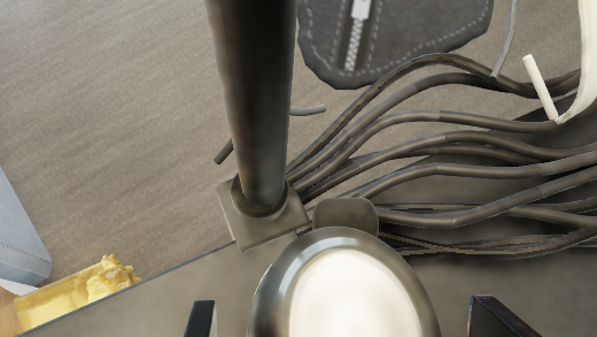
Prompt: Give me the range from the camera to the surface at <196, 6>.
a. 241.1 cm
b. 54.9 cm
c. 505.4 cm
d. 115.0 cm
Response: d.

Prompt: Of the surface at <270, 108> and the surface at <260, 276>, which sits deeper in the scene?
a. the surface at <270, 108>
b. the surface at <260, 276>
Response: b.

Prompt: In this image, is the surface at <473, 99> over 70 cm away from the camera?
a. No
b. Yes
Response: b.

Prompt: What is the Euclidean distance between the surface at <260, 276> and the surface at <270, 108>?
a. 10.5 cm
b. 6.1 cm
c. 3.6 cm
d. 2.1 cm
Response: a.

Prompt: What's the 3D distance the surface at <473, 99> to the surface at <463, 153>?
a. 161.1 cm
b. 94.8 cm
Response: b.

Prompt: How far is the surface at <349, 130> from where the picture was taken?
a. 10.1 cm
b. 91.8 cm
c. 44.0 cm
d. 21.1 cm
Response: d.

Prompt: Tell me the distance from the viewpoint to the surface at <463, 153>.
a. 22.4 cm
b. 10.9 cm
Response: a.

